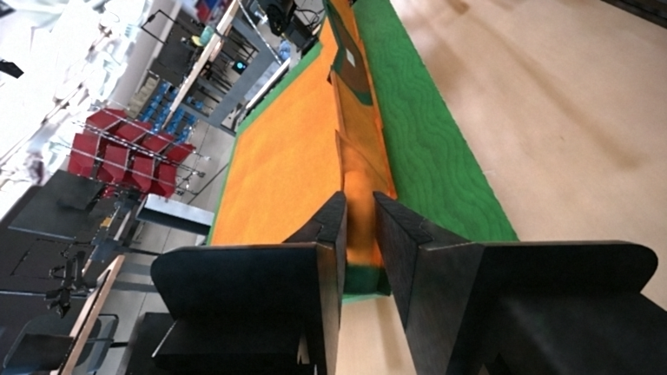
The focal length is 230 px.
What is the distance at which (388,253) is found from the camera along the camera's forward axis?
0.086m

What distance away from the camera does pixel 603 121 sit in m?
0.176

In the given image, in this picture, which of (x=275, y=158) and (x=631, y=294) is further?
(x=275, y=158)

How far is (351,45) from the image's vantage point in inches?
10.65

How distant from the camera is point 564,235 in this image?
0.165 metres

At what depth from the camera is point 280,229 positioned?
0.866ft

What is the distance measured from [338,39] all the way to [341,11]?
86mm

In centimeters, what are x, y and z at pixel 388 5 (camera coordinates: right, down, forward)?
(7.5, -24.8, 31.3)

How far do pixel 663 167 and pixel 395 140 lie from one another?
0.555ft

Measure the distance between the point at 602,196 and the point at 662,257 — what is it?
1.71 inches

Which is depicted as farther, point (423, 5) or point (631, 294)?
point (423, 5)

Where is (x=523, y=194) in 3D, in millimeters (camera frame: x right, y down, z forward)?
(158, 6, 192)

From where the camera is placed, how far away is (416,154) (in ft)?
0.603

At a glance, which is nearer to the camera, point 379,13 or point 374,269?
point 374,269

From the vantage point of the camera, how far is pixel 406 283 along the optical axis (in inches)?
2.77

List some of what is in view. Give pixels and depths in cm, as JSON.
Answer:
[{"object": "fan", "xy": [181, 219], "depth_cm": 138.9}]

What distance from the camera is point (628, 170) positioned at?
0.157 metres

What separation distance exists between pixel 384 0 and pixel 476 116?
22.2cm
